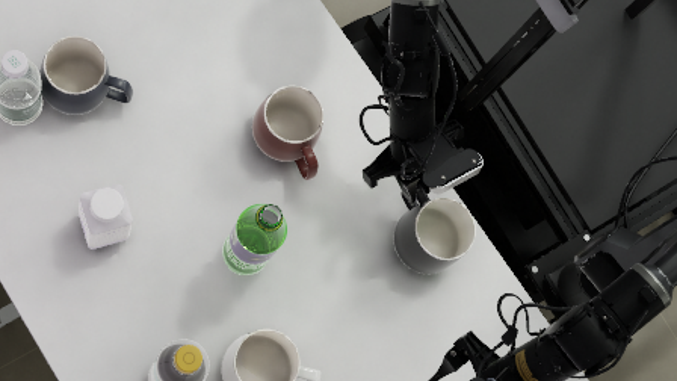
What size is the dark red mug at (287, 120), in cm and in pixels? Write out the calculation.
True size ≈ 10.1 cm
Endpoints: (283, 161), (291, 86)
Apparent size = √((291 - 283)² + (161 - 86)²) = 75 px
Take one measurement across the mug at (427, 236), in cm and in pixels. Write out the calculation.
True size ≈ 10.9 cm
Endpoints: (412, 268), (446, 198)
Apparent size = √((446 - 412)² + (268 - 198)²) = 78 px
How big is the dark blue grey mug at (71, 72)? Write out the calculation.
True size ≈ 10.0 cm
Endpoints: (50, 47), (98, 105)
Apparent size = √((98 - 50)² + (105 - 47)²) = 75 px
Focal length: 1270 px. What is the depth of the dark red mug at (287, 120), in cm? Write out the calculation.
Depth = focal length × true size / apparent size = 1270 × 10.1 / 75 = 171.0 cm
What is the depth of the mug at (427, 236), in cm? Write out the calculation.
Depth = focal length × true size / apparent size = 1270 × 10.9 / 78 = 177.5 cm
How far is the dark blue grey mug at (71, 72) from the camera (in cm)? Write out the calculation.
Depth = focal length × true size / apparent size = 1270 × 10.0 / 75 = 169.3 cm
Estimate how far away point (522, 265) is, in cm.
233.9
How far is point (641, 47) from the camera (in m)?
1.96
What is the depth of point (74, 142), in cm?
168.6
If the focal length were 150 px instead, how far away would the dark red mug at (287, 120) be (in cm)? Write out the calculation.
Depth = focal length × true size / apparent size = 150 × 10.1 / 75 = 20.2 cm
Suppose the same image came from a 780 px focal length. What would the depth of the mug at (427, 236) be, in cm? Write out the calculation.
Depth = focal length × true size / apparent size = 780 × 10.9 / 78 = 109.0 cm
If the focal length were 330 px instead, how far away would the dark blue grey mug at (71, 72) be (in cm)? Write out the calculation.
Depth = focal length × true size / apparent size = 330 × 10.0 / 75 = 44.0 cm
